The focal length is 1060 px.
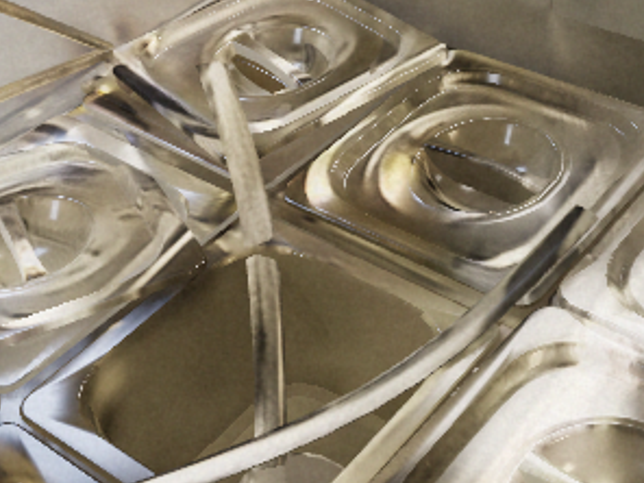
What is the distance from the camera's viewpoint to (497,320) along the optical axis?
463 mm

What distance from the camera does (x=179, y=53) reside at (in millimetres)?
678

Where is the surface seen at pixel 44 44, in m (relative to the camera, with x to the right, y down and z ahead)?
(-0.179, -0.128, 0.728)

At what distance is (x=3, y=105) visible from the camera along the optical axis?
679 mm

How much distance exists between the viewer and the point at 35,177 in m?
0.618

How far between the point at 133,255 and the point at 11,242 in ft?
0.219

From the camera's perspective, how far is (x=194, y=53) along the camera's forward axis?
675 millimetres

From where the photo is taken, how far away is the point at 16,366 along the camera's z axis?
0.500 m

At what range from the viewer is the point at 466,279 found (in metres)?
0.493

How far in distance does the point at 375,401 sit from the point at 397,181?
0.155m

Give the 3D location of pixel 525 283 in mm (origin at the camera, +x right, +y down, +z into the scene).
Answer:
(92, 19, 470)

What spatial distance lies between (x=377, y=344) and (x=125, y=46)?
276 millimetres

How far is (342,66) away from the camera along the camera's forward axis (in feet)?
2.085

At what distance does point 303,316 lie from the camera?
0.555 m

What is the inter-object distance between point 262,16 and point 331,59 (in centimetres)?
7.4

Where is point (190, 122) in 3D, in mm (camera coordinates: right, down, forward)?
(-72, -65, 605)
